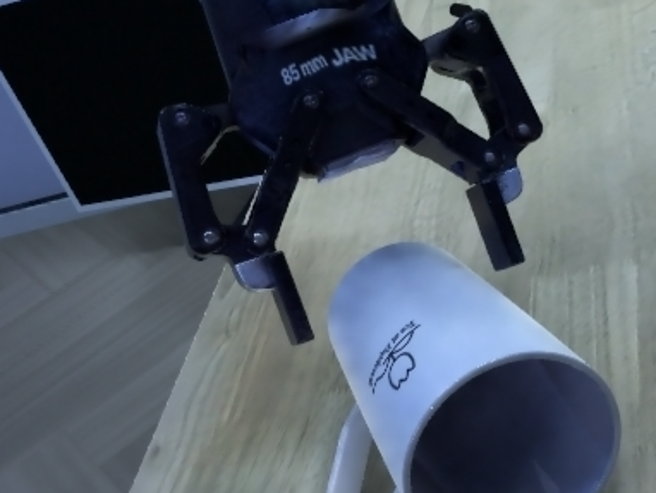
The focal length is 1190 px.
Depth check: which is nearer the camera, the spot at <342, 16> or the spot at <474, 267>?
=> Of the spot at <342, 16> and the spot at <474, 267>, the one in front from the camera's view is the spot at <342, 16>.
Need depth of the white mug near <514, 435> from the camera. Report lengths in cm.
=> The white mug near <514, 435> has a depth from the camera of 48.6cm.
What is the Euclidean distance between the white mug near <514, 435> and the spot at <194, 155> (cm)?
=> The white mug near <514, 435> and the spot at <194, 155> are 17.2cm apart.
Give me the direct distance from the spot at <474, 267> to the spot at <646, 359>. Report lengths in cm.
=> The direct distance between the spot at <474, 267> and the spot at <646, 359> works out to 12.3cm.
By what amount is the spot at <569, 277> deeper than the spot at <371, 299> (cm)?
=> Along the viewing axis, the spot at <569, 277> lies beyond the spot at <371, 299> by 8.1cm.
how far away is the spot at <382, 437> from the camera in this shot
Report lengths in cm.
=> The camera is separated from the spot at <382, 437> by 43.8cm.
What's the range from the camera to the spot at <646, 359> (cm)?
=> Measured from the camera, the spot at <646, 359> is 50.1cm away.
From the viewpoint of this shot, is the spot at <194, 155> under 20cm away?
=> no
